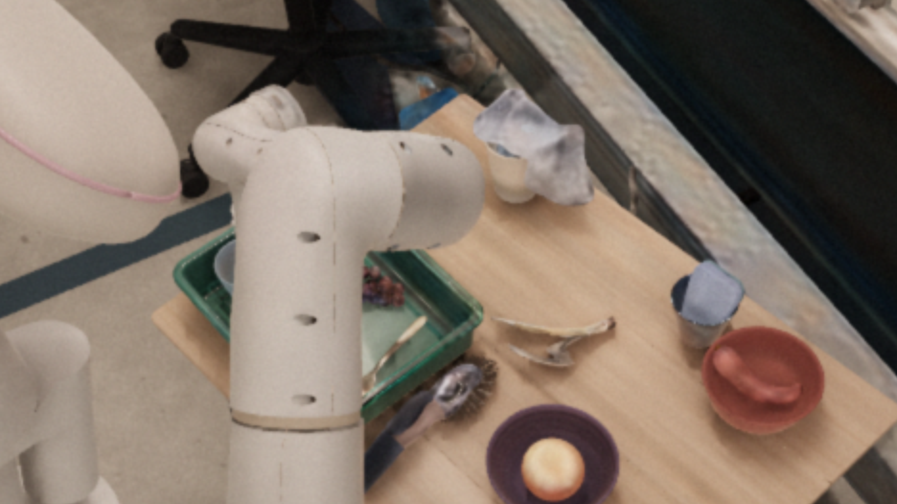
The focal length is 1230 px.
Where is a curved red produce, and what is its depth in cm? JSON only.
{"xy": [733, 363], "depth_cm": 150.8}
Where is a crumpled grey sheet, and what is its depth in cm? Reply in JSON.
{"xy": [560, 161], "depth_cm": 166.6}
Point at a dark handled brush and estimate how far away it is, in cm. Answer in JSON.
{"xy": [399, 434], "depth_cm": 149.2}
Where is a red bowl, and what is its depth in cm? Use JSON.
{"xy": [765, 359], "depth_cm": 155.9}
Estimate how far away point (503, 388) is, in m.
1.581
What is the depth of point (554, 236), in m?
1.717
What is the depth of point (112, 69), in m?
0.656
